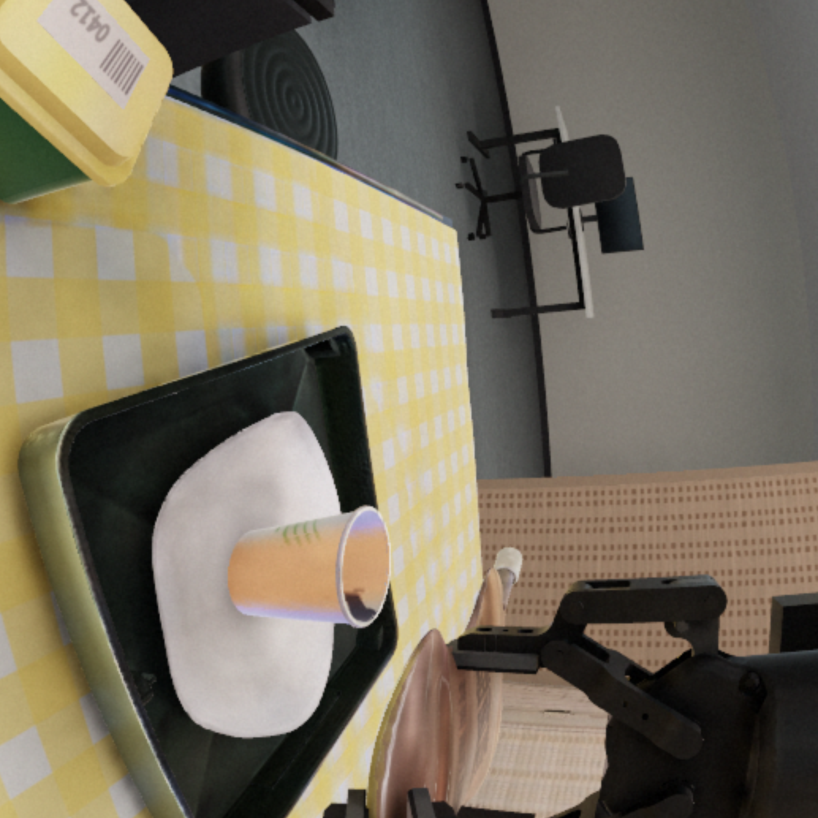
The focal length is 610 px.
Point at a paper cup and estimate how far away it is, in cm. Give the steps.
Pixel: (309, 556)
Opposite edges: (309, 520), (309, 620)
Size in pixels = 620 - 520 = 100 px
Actual size ≈ 5.8 cm
Distance = focal length · actual size / size in pixels = 610 · 5.8 / 100 = 35.4 cm
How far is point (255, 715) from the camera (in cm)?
32.8
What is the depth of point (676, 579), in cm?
19.6
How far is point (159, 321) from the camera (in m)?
0.31
